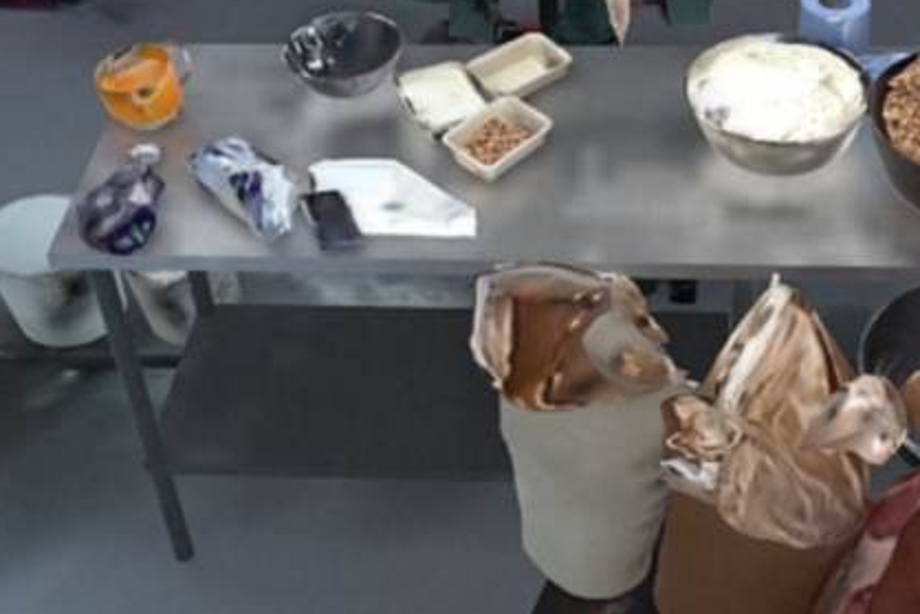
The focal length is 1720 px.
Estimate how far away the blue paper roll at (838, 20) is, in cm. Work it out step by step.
True size ≈ 12.4 cm
Opposite edges: (799, 20), (869, 20)
Size in pixels = 869 − 799 = 70 px
Distance = focal length × true size ÷ size in pixels = 1720 × 12.4 ÷ 70 = 304.7 cm
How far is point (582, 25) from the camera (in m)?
3.612
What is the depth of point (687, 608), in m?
2.605
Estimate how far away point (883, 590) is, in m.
2.152
